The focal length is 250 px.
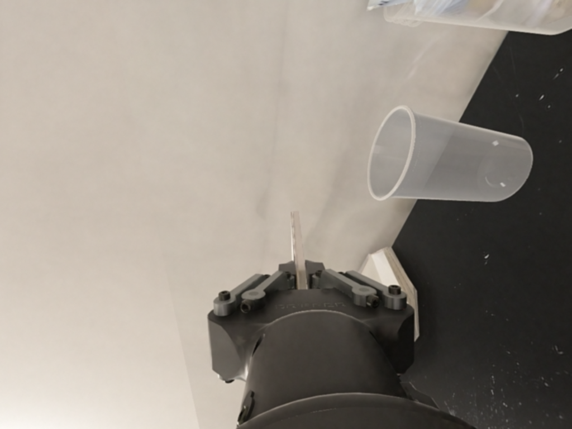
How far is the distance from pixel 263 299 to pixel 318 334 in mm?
48

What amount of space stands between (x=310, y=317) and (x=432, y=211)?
310 mm

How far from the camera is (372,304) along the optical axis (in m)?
0.112

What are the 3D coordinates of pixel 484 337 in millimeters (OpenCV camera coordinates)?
(181, 112, 232)

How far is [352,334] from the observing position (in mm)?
76

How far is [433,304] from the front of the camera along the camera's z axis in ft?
0.998

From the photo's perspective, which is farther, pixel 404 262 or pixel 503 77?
pixel 404 262

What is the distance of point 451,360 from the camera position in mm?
266

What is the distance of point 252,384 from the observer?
6.9 cm

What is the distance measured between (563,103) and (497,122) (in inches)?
2.25

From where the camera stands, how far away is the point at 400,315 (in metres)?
0.107

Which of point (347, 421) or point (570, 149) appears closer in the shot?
point (347, 421)

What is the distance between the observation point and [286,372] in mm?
61

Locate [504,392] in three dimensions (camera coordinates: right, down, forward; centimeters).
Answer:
(17.8, 14.5, 20.7)

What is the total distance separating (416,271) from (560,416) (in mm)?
186

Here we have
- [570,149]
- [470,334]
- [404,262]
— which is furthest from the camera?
[404,262]

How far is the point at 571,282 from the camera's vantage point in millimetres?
173
